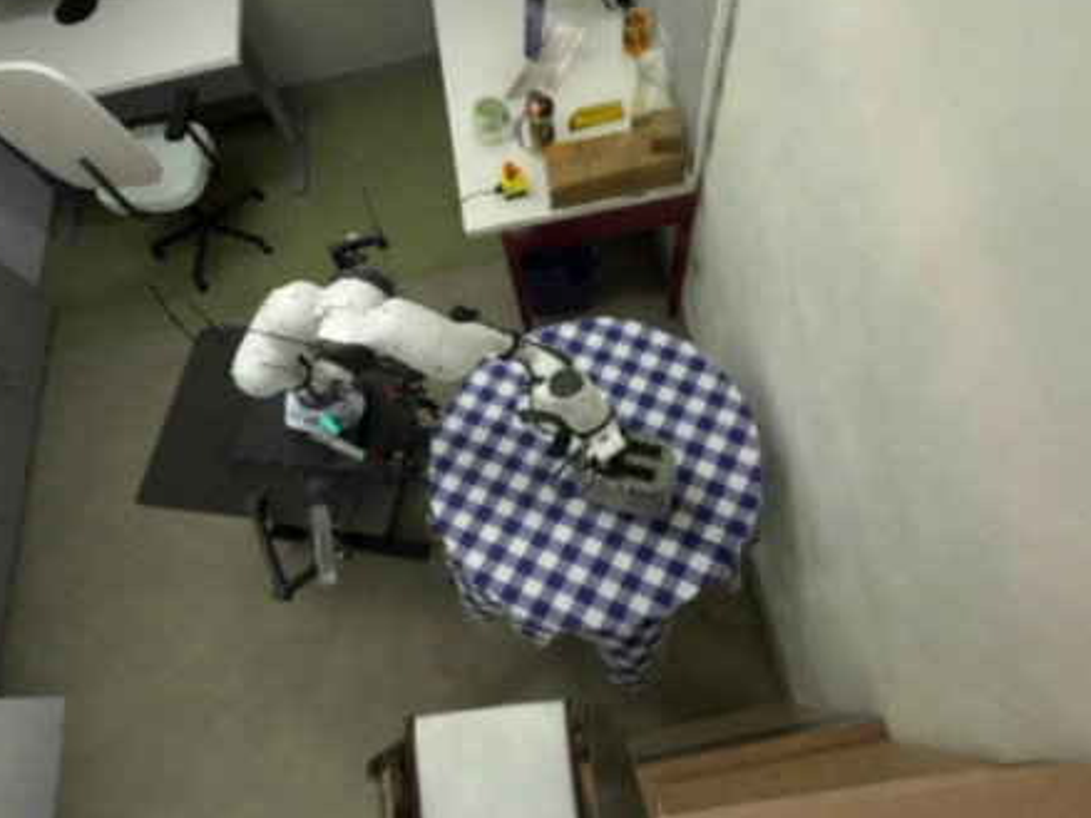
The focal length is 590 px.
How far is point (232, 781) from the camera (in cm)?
216.1
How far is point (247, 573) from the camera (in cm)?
242.4
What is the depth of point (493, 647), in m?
2.214
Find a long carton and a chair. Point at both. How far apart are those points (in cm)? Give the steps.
Long carton: at (577, 170), depth ≈ 186.2 cm
Chair: at (510, 779), depth ≈ 155.1 cm
Difference in the image plane ≈ 178.7 cm
Depth difference = 186.2 - 155.1 = 31.1 cm
Distance = sqrt(difference in the image plane^2 + depth difference^2) = sqrt(178.7^2 + 31.1^2) = 181.4 cm
